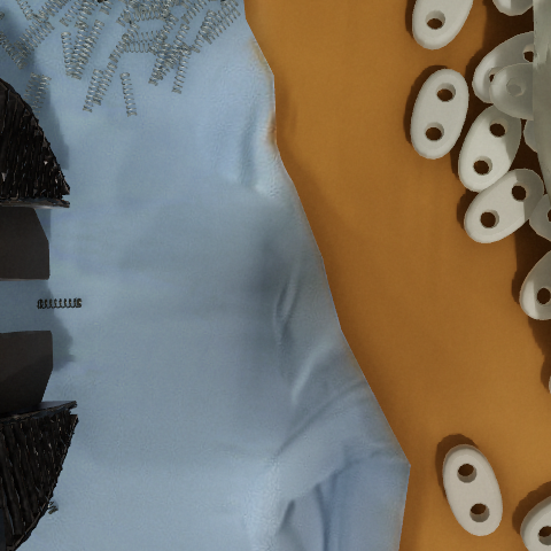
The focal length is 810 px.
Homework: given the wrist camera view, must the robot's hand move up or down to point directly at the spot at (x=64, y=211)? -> Up.
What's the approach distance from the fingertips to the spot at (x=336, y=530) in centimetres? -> Approximately 1.4 centimeters.
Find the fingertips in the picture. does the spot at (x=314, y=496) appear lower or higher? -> Lower.
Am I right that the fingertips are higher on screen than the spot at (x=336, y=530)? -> Yes.
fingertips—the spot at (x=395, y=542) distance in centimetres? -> Approximately 10.3 centimeters.
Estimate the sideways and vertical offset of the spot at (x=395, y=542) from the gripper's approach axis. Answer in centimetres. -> Right by 8.5 centimeters, down by 5.7 centimeters.
